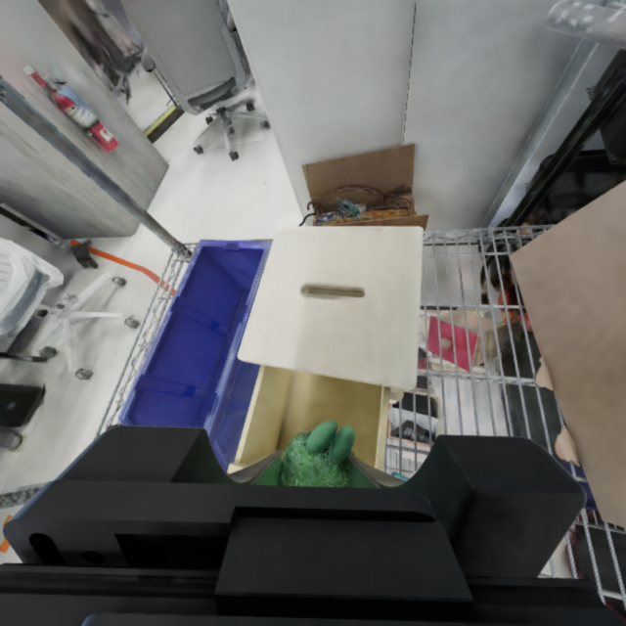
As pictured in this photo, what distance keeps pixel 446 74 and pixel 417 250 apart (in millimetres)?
881

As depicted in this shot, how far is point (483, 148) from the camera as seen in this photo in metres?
0.902

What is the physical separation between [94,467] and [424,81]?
3.568 ft

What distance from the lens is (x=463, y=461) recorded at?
0.141 feet

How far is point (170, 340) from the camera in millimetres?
373

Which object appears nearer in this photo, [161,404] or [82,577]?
[82,577]

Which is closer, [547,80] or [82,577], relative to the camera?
[82,577]

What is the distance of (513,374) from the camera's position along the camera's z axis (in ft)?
2.155

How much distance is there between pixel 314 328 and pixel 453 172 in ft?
3.718

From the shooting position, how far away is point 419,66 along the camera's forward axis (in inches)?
28.43

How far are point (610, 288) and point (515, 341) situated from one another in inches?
17.89

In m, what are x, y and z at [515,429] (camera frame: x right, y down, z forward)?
(0.512, 0.295, 0.623)

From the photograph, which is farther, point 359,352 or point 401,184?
point 401,184

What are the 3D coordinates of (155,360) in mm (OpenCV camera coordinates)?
(-226, 68, 352)

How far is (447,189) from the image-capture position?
1073mm

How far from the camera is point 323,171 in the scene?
1.041 metres

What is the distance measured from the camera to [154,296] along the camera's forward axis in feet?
1.871
